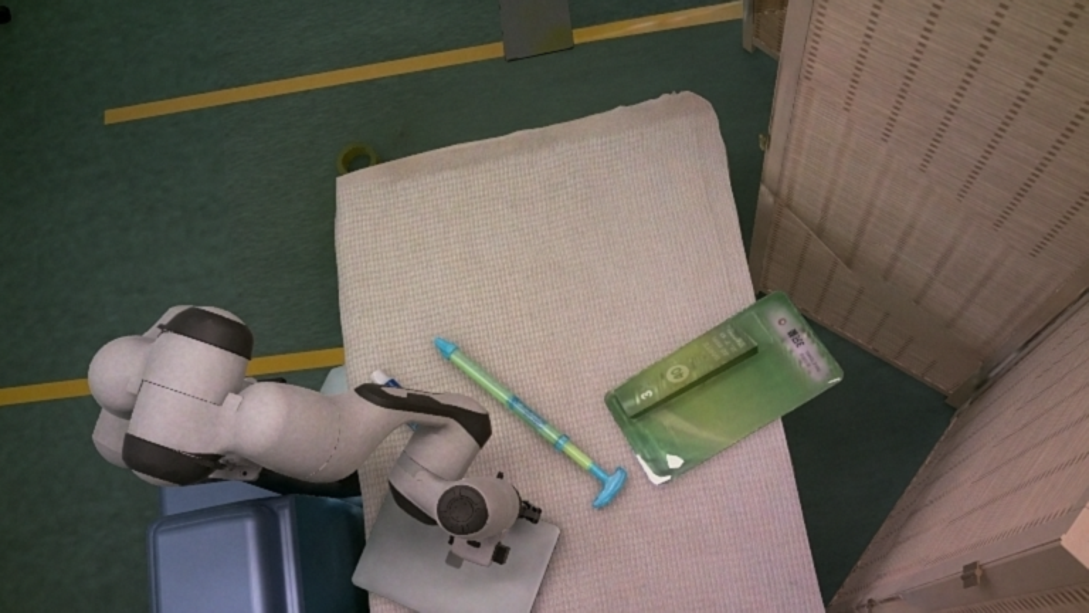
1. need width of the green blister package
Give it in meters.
0.18 metres
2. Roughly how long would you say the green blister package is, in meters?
0.37 metres
